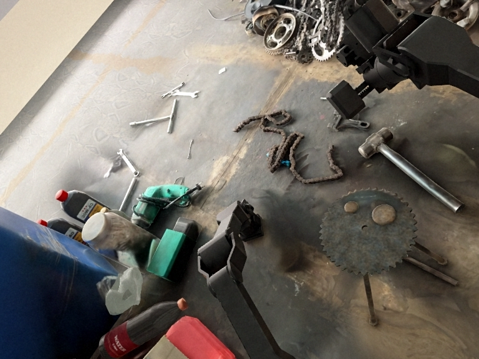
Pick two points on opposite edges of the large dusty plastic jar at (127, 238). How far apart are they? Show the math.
Actual span ≈ 12.0 cm
Edges: (116, 261), (135, 224)
Span in pixels = √((135 - 116)² + (261 - 224)²) = 42 px
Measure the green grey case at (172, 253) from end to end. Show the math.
Actual span ≈ 19.3 cm
Edges: (161, 277), (189, 218)
Span in pixels = √((189 - 161)² + (277 - 218)²) = 65 px
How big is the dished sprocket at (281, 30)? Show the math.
Actual span ≈ 17.0 cm
Edges: (272, 54), (289, 11)
Span in pixels = √((289 - 272)² + (54 - 11)²) = 46 px
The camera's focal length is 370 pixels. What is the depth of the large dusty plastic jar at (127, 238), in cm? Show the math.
Depth = focal length × actual span / span in pixels = 370 × 12.0 / 42 = 105.7 cm
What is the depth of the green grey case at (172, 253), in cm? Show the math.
Depth = focal length × actual span / span in pixels = 370 × 19.3 / 65 = 109.9 cm
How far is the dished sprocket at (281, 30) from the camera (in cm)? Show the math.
Depth = focal length × actual span / span in pixels = 370 × 17.0 / 46 = 136.7 cm
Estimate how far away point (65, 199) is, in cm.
125.3
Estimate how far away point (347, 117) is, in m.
0.649
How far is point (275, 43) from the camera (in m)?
1.457
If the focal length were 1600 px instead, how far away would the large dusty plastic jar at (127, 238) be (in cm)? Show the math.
Depth = focal length × actual span / span in pixels = 1600 × 12.0 / 42 = 457.1 cm
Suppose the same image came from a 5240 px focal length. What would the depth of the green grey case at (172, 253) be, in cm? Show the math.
Depth = focal length × actual span / span in pixels = 5240 × 19.3 / 65 = 1555.9 cm
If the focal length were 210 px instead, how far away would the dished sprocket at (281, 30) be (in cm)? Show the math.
Depth = focal length × actual span / span in pixels = 210 × 17.0 / 46 = 77.6 cm
